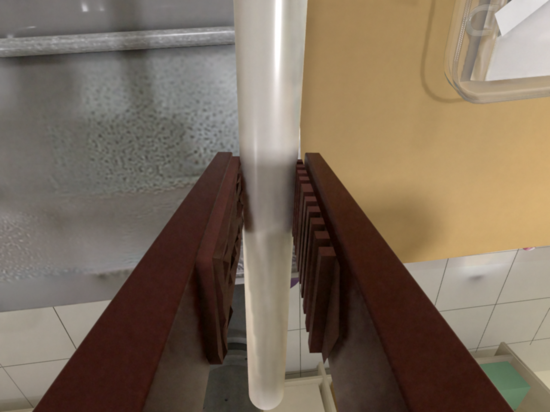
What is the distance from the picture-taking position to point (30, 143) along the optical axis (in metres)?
0.201

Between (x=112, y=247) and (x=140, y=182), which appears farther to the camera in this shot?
(x=112, y=247)

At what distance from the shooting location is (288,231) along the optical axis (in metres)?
0.078

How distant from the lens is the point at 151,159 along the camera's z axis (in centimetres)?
21.5

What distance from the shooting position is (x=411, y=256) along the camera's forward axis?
29.1cm

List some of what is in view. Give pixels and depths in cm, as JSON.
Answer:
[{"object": "long white tube", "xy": [279, 70], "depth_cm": 5.7}, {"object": "thin grey rod", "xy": [169, 36], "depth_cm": 17.3}]

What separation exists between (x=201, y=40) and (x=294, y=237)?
0.529ft

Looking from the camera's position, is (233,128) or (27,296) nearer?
(233,128)

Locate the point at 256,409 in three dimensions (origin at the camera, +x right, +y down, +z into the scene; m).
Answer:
(-0.028, 0.316, 0.439)

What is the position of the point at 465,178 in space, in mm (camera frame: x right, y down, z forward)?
(173, -25, 257)

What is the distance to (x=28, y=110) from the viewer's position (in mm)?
191

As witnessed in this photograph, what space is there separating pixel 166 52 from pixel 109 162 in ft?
0.298

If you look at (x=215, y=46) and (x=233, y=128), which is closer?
(x=215, y=46)

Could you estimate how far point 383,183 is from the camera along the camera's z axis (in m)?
0.250

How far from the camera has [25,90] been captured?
0.186m

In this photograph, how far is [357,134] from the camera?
0.746 feet

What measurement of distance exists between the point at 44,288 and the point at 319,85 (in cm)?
29.6

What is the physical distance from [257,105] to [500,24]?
218mm
